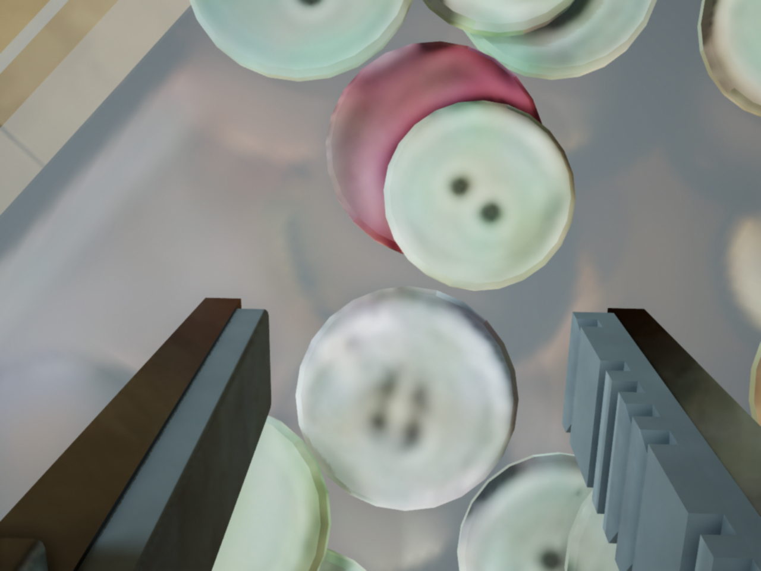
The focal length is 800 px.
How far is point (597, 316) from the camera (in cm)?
7.7
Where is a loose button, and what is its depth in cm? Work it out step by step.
Location: (436, 417)
Edge pixels: (340, 309), (473, 487)
Size in pixels = √((473 − 340)² + (487 − 309)²) = 222 px
True size ≈ 2.5 cm
Distance = focal length × true size / size in pixels = 800 × 2.5 / 222 = 9.0 cm
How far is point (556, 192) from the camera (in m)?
0.090
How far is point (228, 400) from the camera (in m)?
0.062
